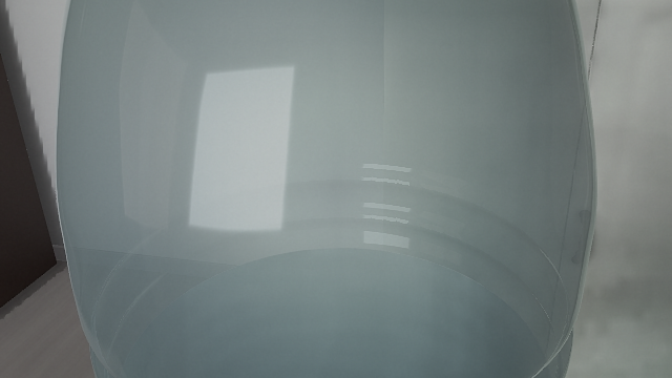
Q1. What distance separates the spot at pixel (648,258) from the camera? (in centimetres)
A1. 128.3 centimetres

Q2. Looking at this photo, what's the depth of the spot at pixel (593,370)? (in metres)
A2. 1.434 metres

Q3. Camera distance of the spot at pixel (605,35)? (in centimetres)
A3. 111.9 centimetres

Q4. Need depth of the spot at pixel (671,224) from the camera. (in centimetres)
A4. 123.8 centimetres

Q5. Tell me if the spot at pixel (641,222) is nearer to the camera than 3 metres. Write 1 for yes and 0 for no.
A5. 1

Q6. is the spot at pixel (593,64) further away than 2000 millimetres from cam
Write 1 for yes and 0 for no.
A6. 0

